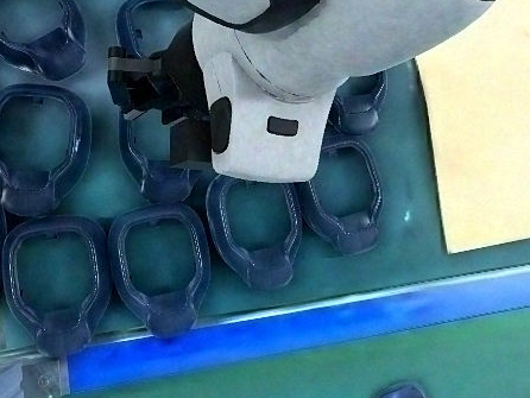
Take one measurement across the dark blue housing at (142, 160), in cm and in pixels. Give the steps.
Actual span ~ 8.3 cm
Opposite edges: (117, 141), (188, 195)
Apparent span = sqrt((188 - 117)**2 + (195 - 141)**2) = 89 px
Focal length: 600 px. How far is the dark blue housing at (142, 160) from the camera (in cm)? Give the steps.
Depth = focal length * actual span / apparent span = 600 * 8.3 / 89 = 56.0 cm
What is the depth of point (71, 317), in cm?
51.3
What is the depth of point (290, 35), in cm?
28.9
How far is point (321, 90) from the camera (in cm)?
33.7
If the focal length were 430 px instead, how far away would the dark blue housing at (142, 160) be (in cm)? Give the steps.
Depth = focal length * actual span / apparent span = 430 * 8.3 / 89 = 40.1 cm
